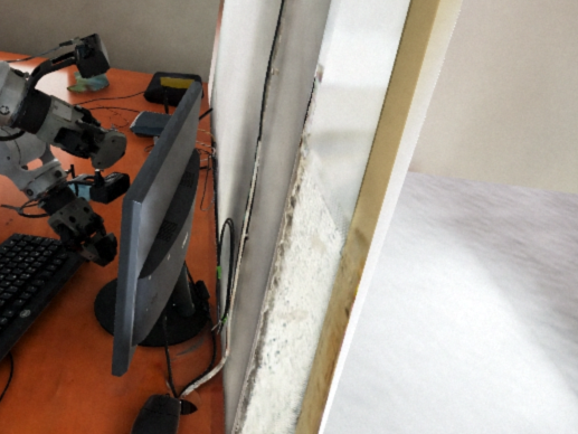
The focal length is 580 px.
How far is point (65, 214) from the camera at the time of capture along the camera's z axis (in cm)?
96.0

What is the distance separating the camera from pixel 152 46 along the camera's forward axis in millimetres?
2151

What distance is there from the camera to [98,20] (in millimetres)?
2079

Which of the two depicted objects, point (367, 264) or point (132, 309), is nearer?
point (367, 264)

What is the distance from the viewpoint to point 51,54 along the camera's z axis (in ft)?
6.942

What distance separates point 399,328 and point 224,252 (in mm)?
1431

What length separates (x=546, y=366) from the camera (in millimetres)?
2360

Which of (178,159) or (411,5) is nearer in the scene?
(411,5)

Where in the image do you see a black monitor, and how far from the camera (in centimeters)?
[166, 194], 84.3 centimeters

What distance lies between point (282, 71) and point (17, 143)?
0.483 m

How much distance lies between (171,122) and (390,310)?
5.876 ft

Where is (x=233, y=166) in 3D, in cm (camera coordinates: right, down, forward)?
(-11.0, -10.0, 114.2)

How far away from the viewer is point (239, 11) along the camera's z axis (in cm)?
149.0

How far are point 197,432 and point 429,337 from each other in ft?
5.604

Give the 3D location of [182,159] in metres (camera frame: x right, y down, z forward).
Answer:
(-0.177, -0.096, 0.961)

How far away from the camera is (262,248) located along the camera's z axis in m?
0.711

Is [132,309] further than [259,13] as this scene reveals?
No

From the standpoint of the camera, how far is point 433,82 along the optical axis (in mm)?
546
